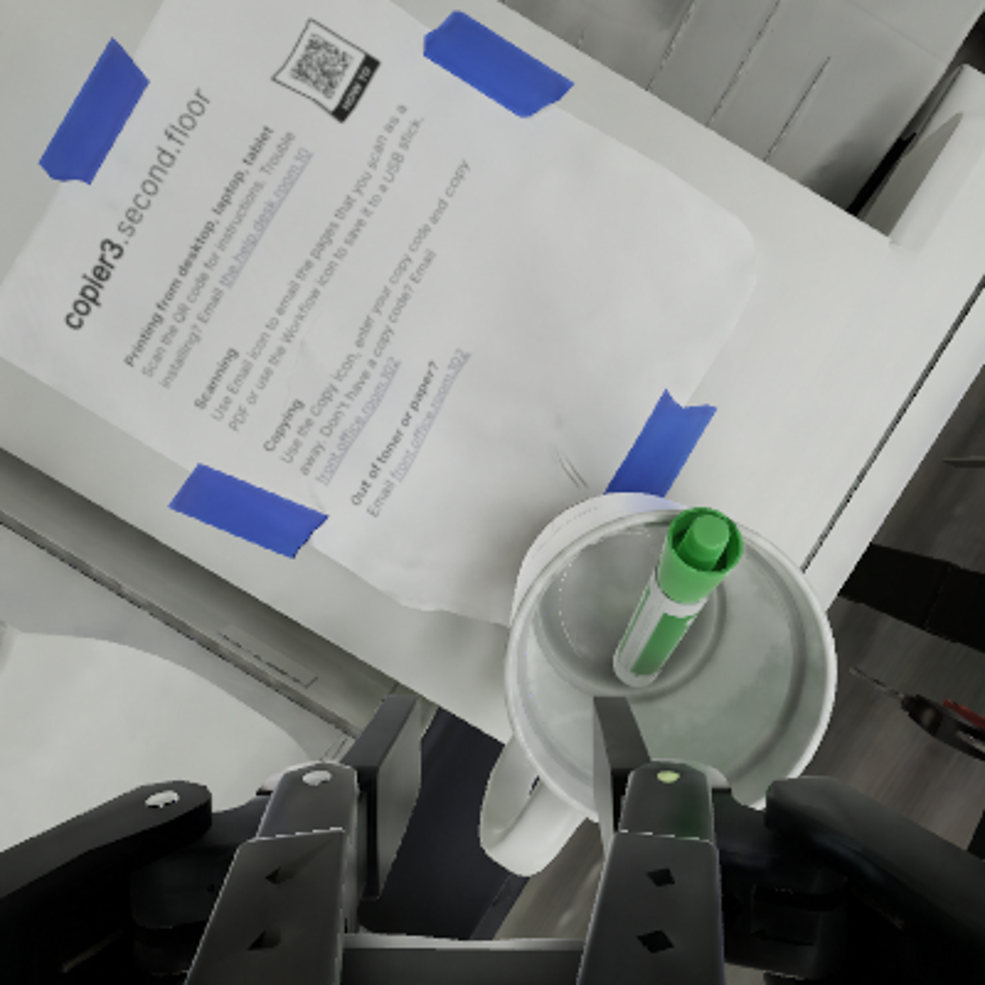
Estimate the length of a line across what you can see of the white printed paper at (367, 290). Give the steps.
Real span: about 30.5 cm
Opposite edges: (67, 110), (677, 476)
Span in pixels = sqrt((677 - 67)^2 + (476 - 110)^2) = 711 px
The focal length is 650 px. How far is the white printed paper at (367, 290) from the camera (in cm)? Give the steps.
Distance = focal length * real span / span in pixels = 650 * 30.5 / 711 = 27.9 cm
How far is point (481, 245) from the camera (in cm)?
27.8
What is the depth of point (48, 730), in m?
0.24
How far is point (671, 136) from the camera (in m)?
0.28
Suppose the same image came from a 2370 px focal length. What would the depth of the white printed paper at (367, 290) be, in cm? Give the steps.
Distance = focal length * real span / span in pixels = 2370 * 30.5 / 711 = 101.7 cm
